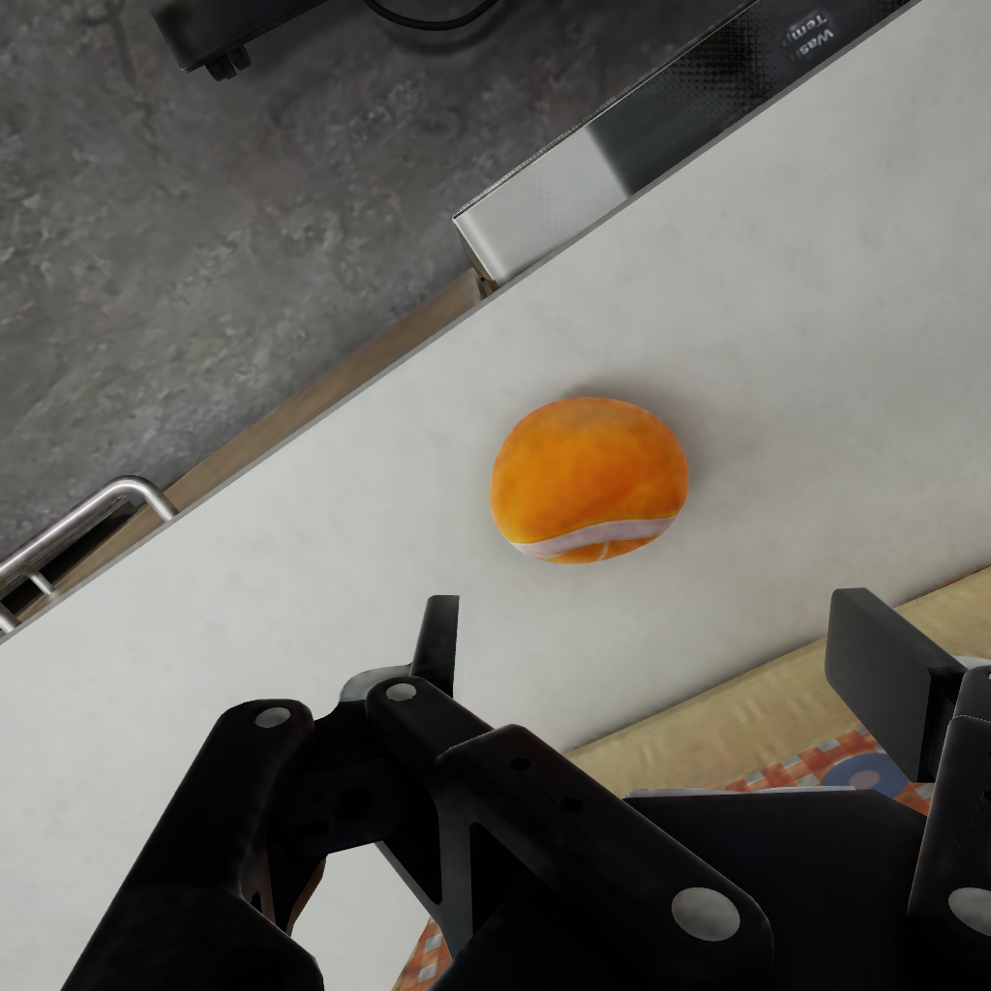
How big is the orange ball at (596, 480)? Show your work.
Real size ≈ 5.1 cm
Edges: (490, 480), (688, 480)
Size in the image = 688 - 490 = 198 px
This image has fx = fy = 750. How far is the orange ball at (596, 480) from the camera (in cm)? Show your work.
Depth = focal length · real size / size in the image = 750 · 5.1 / 198 = 19.3 cm
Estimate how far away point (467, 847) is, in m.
0.09
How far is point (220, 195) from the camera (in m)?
1.01
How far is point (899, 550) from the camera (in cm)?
25.0
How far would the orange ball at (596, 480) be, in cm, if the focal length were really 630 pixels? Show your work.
Depth = focal length · real size / size in the image = 630 · 5.1 / 198 = 16.2 cm
